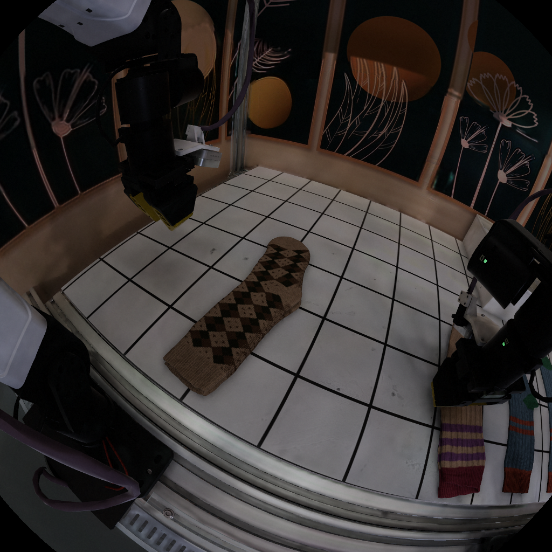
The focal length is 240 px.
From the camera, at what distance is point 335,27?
1.293 ft

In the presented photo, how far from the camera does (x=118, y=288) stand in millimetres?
335

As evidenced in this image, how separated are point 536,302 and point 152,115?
39.0 centimetres

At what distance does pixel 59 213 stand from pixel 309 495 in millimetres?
587

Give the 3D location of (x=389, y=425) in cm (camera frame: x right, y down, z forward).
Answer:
(13.6, 17.9, 23.1)

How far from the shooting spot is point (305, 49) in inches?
18.56

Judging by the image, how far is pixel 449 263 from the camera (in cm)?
49.6

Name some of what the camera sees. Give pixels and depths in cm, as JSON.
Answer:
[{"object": "brown argyle sock", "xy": [191, 388], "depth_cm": 24.2}, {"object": "beige sock", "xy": [445, 488], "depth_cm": 15.7}, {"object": "striped sock", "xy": [460, 448], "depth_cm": 18.9}]

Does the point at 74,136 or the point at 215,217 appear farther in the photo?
the point at 215,217

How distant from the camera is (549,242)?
41.7cm

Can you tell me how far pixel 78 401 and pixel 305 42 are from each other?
2.805 ft

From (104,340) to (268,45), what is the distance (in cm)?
84.5

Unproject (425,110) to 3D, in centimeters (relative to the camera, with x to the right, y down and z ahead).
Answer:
(39.3, -43.5, 44.9)

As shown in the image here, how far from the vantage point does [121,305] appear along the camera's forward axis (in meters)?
0.312

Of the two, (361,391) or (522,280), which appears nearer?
(522,280)

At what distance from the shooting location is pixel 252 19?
6.73 inches

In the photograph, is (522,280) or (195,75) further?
(195,75)

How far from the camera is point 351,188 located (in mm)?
694
